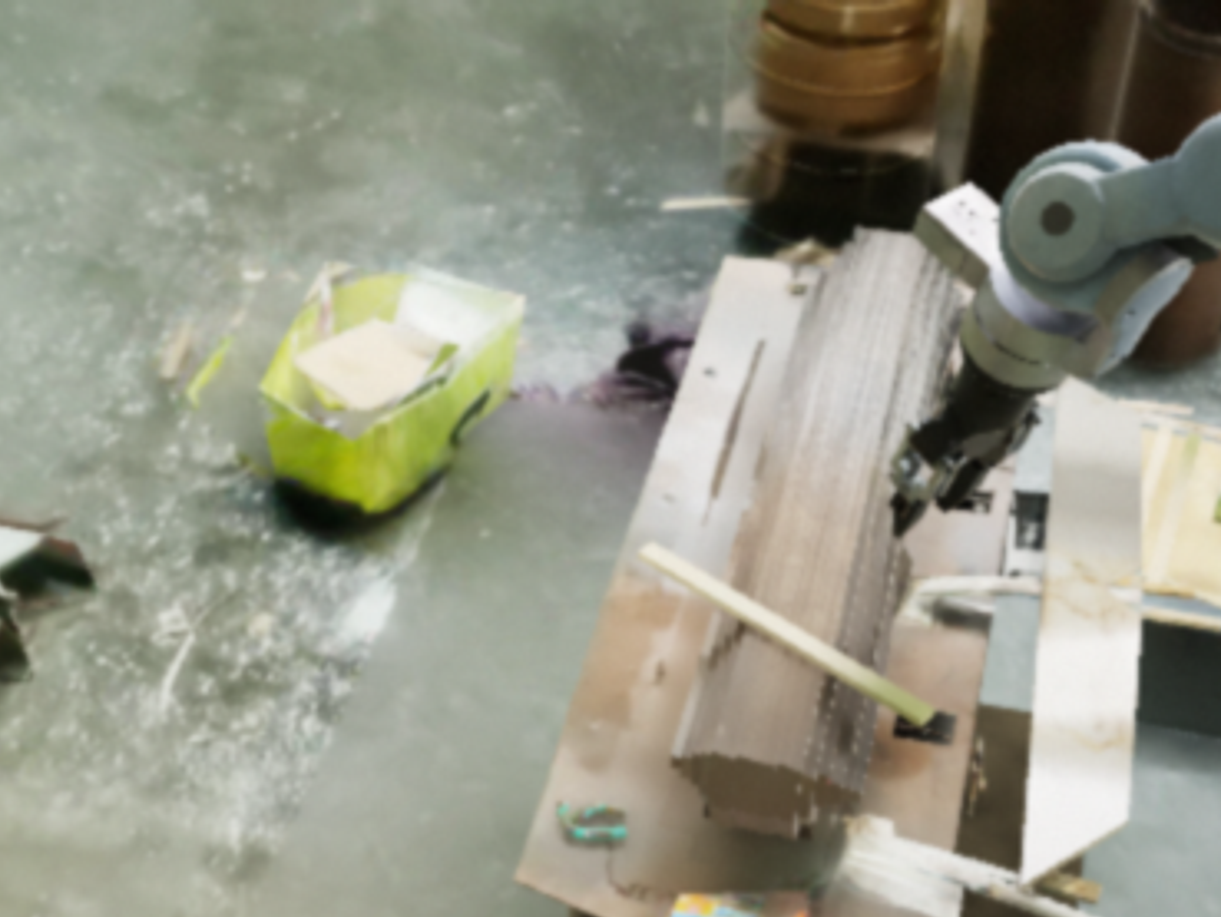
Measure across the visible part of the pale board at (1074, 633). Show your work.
Actual size ~ 6.9 cm
Edges: (1039, 631), (1137, 638)
Size in pixels = sqrt((1137 - 1039)**2 + (638 - 631)**2) = 98 px
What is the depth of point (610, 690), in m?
1.724
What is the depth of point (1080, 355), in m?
1.366
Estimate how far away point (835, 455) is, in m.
1.736
